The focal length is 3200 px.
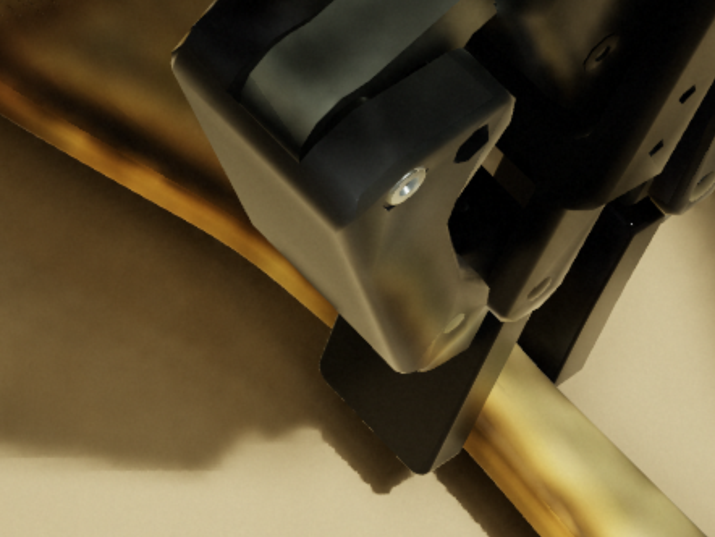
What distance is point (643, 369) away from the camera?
17.84 inches

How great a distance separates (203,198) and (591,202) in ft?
0.259

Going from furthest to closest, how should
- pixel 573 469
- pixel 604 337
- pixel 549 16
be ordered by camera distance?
pixel 604 337, pixel 573 469, pixel 549 16

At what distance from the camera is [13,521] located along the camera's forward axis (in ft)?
1.340

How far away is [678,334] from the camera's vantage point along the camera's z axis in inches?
18.07

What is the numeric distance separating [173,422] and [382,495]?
30mm

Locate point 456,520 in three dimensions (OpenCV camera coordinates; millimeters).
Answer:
(13, 34, 428)

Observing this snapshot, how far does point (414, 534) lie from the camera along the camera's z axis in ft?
1.395

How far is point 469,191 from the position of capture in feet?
1.246

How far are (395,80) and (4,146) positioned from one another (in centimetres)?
12.8

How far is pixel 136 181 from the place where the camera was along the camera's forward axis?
42.8 cm

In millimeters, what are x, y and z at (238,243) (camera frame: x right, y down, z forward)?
(-16, -3, 428)

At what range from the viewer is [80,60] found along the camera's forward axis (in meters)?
0.432

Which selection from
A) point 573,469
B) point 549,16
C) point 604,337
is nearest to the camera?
point 549,16

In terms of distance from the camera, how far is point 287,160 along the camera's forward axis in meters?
0.321

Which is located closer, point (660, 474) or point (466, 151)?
point (466, 151)

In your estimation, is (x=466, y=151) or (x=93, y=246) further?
(x=93, y=246)

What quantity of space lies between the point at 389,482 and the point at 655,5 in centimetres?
10.6

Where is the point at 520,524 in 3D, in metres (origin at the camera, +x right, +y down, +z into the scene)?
(0.022, 0.035, 0.431)

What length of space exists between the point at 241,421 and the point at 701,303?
0.076 m

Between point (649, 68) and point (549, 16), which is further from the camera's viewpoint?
point (649, 68)

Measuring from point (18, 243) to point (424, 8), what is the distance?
125 mm

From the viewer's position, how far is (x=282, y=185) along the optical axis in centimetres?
32.5
